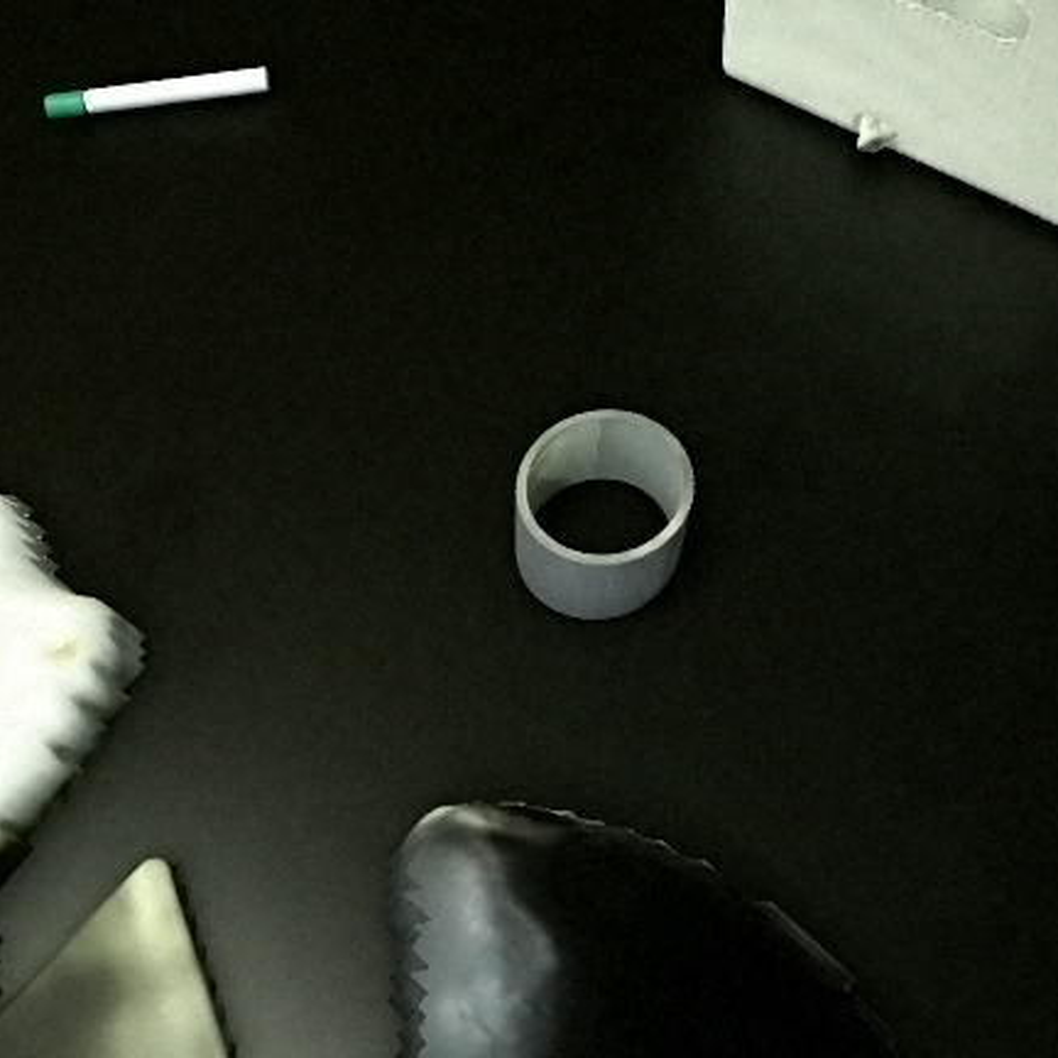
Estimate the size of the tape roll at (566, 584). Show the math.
True size ≈ 10.3 cm
Edge pixels: (604, 409), (604, 619)
Size in pixels = 619 − 409 = 210 px
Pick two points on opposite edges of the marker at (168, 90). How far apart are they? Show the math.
True size ≈ 15.6 cm
Edge pixels: (44, 107), (268, 78)
Size in pixels = √((268 − 44)² + (107 − 78)²) = 226 px
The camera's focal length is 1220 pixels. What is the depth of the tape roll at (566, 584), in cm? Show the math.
Distance from the camera = focal length × true size ÷ size in pixels = 1220 × 10.3 ÷ 210 = 59.8 cm
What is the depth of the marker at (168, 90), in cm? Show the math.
Distance from the camera = focal length × true size ÷ size in pixels = 1220 × 15.6 ÷ 226 = 84.2 cm
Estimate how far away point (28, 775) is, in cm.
55.7
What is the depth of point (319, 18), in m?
0.885
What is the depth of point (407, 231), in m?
0.761
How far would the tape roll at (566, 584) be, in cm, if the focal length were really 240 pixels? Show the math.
Distance from the camera = focal length × true size ÷ size in pixels = 240 × 10.3 ÷ 210 = 11.8 cm
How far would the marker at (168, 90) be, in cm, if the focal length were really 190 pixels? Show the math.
Distance from the camera = focal length × true size ÷ size in pixels = 190 × 15.6 ÷ 226 = 13.1 cm
